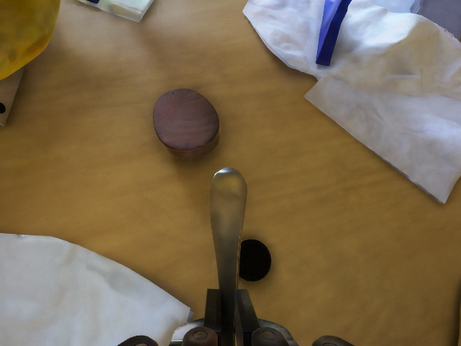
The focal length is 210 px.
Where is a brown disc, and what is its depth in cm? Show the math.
Pixel: (185, 133)
Edge pixels: (156, 133), (217, 113)
Apparent size = √((217 - 156)² + (133 - 113)²) = 64 px
Real size ≈ 5.4 cm
Distance from the camera = focal length × real size / apparent size = 210 × 5.4 / 64 = 17.7 cm
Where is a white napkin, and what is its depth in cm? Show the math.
Pixel: (392, 94)
Edge pixels: (333, 119), (414, 13)
Apparent size = √((414 - 333)² + (119 - 13)²) = 133 px
Real size ≈ 14.2 cm
Distance from the camera = focal length × real size / apparent size = 210 × 14.2 / 133 = 22.4 cm
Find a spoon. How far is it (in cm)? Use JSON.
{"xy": [232, 199], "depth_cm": 12.8}
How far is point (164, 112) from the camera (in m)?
0.179
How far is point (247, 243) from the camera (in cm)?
17.2
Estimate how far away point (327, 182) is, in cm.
19.7
